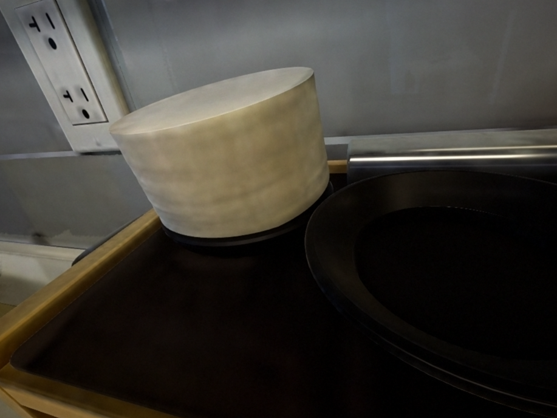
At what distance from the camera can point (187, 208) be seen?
0.072 meters

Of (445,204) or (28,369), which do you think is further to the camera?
(445,204)

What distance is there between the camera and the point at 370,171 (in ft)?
0.311

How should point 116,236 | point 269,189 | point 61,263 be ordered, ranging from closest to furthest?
1. point 269,189
2. point 116,236
3. point 61,263

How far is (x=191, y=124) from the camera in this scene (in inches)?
2.32

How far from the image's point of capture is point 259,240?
0.074m

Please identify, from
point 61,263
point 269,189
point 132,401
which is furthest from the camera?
point 61,263

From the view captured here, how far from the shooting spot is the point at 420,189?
8.2 centimetres

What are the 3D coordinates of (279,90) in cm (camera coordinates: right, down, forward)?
(0.0, -3.1, 6.8)

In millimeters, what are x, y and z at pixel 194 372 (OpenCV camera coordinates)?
(-16, 31, 50)

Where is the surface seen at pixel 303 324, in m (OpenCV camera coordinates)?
(0.005, 0.024, 0.056)

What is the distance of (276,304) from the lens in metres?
0.062

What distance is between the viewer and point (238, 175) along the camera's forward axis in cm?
6.6

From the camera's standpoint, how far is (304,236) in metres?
0.084

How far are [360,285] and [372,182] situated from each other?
1.56 inches

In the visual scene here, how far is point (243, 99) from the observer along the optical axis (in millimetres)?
69

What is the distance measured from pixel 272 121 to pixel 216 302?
4.6cm

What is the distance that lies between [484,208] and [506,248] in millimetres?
13

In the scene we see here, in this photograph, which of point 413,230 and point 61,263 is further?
point 61,263

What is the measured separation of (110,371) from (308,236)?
4.8 cm

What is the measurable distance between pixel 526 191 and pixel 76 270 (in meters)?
0.128

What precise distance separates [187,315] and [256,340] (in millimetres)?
19

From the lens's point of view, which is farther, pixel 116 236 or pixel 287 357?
pixel 116 236
